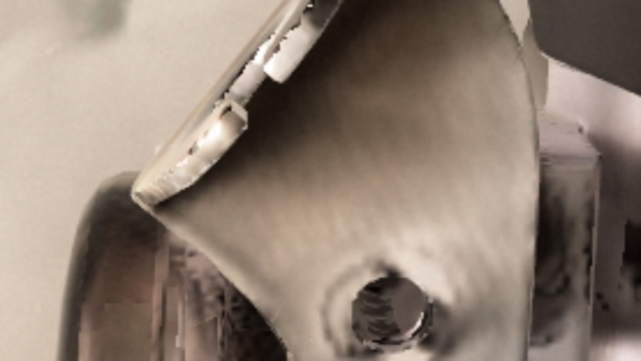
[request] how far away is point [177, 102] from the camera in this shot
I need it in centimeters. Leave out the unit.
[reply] 20.8
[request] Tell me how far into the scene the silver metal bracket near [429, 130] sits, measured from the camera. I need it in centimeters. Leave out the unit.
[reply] 11.9
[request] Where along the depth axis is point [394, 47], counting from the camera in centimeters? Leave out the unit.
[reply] 11.8
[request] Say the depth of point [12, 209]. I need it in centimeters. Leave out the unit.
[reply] 20.3
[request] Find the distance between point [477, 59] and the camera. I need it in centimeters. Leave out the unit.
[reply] 11.8
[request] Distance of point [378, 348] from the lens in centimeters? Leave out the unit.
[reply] 12.3
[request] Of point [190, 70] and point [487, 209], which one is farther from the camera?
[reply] point [190, 70]
